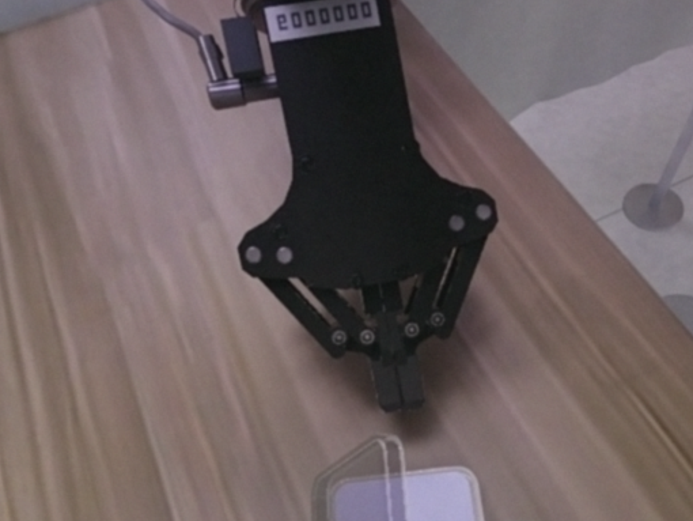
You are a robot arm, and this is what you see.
Prompt: Is the spot at pixel (382, 155) less than 40 cm away from where the picture was taken? (Y/N)
Response: Y

Prompt: The spot at pixel (473, 189) or the spot at pixel (459, 378), farther from camera?
Response: the spot at pixel (459, 378)

Prompt: What depth does the camera see the spot at pixel (101, 206) at?
Response: 33.9 cm

Prompt: depth of the spot at pixel (470, 276)
Response: 21.0 cm

Prompt: Between the spot at pixel (459, 378) and the spot at pixel (473, 189), how far is it?
Response: 8.9 cm

Prompt: Who's closer to the camera, the spot at pixel (209, 158) or the spot at pixel (648, 116)?
Response: the spot at pixel (209, 158)

Prompt: Give an estimate of the distance between the spot at pixel (101, 206) and the spot at pixel (648, 116).
Response: 133.3 cm

